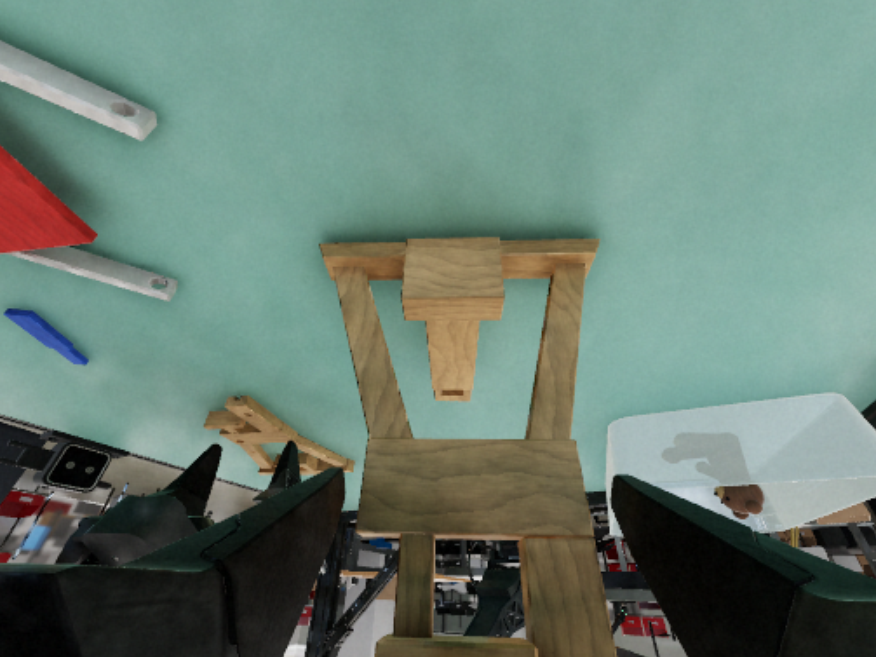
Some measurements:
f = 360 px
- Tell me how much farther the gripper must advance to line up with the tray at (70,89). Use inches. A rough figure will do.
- Approximately 1 inch.
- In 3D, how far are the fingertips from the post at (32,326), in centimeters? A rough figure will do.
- Around 29 centimeters to the post at (32,326).
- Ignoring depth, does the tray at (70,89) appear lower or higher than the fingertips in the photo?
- The tray at (70,89) is higher in the photo.
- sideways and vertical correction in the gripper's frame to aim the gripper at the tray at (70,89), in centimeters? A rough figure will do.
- Move the gripper 13 centimeters left and 12 centimeters up.
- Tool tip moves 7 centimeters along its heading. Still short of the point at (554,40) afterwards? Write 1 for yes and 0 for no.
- 0
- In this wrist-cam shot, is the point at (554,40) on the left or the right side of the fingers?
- Right.
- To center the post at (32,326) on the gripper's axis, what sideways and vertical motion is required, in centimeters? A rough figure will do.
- The sideways and vertical offset from the gripper's axis to the post at (32,326) is 27 centimeters left and 4 centimeters up.
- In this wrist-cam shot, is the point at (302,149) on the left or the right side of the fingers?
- Left, judging by the image.
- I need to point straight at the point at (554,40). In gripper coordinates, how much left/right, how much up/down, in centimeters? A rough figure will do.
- To center the point at (554,40) on the tool axis, the gripper moves 2 centimeters right and 13 centimeters up.
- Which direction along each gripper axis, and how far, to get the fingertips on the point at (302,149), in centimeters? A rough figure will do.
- In the gripper's own frame, the offset from the fingertips to the point at (302,149) is 7 centimeters left, 11 centimeters up and 5 centimeters forward.
